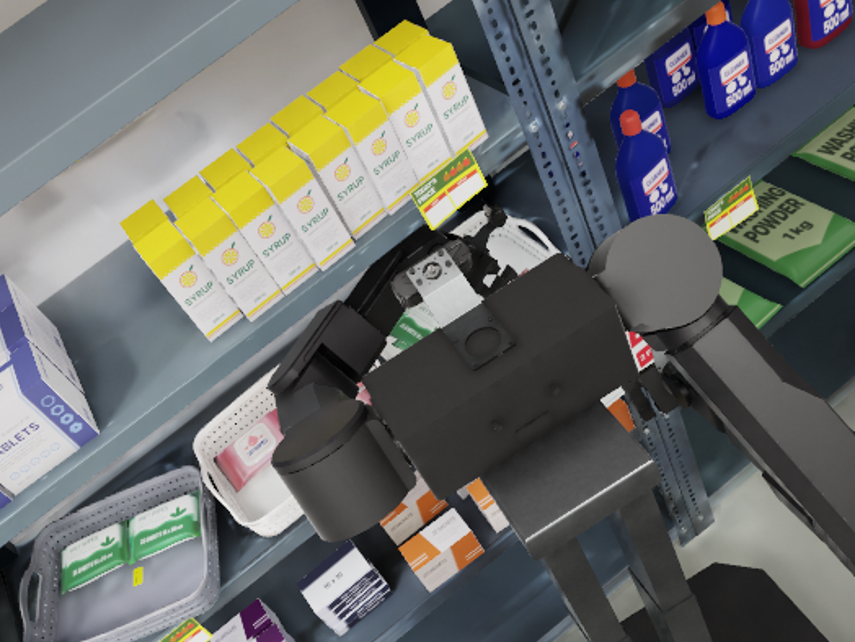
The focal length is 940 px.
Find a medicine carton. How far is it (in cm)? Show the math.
Position in the image: (229, 257)
Opposite edges: (192, 208), (268, 308)
Size in pixels = √((268 - 192)² + (308 - 208)²) = 126 px
True size ≈ 17.3 cm
Depth = focal length · true size / size in pixels = 940 · 17.3 / 126 = 129.1 cm
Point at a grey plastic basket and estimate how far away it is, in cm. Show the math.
Position in the image: (128, 610)
Opposite edges: (19, 608), (216, 529)
Size in pixels = √((216 - 19)² + (608 - 529)²) = 212 px
True size ≈ 35.4 cm
Depth = focal length · true size / size in pixels = 940 · 35.4 / 212 = 157.0 cm
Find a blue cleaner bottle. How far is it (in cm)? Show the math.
Position in the image: (726, 66)
Opposite edges: (696, 65), (750, 54)
Size in pixels = √((750 - 696)² + (65 - 54)²) = 55 px
True size ≈ 9.6 cm
Depth = focal length · true size / size in pixels = 940 · 9.6 / 55 = 164.1 cm
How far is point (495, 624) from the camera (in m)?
2.095
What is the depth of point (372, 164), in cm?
125.3
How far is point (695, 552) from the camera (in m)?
2.087
